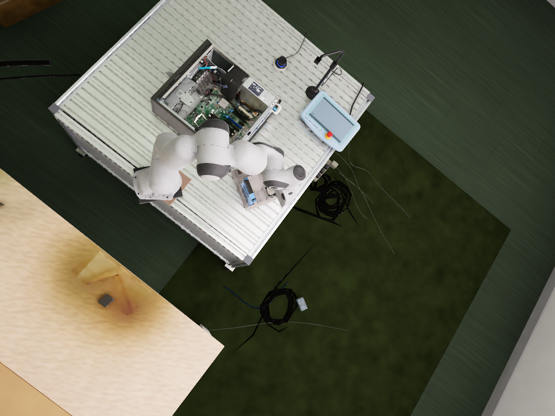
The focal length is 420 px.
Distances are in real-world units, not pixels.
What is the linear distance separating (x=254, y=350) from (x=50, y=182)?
1.68 m

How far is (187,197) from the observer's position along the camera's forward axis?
6.768 ft

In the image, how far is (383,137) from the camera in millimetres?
3227

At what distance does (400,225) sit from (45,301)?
7.709 ft

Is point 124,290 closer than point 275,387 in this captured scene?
Yes

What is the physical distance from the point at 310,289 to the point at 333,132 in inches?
46.09

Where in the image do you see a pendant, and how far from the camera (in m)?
(339,121), 2.272 m

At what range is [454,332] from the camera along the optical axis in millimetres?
3107

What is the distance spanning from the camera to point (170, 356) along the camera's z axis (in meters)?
1.97

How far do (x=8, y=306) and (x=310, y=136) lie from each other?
5.409 feet

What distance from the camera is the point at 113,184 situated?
106.71 inches

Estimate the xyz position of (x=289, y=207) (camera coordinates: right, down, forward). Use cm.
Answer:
(6.3, -0.1, 217.8)

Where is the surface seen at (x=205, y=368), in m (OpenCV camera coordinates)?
(-0.344, 0.762, 1.996)

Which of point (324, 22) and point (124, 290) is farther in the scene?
point (324, 22)

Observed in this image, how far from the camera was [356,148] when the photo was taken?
315.8 centimetres

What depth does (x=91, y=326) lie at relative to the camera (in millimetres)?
1910

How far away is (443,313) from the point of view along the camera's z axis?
311.1cm

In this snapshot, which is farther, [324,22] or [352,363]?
[324,22]
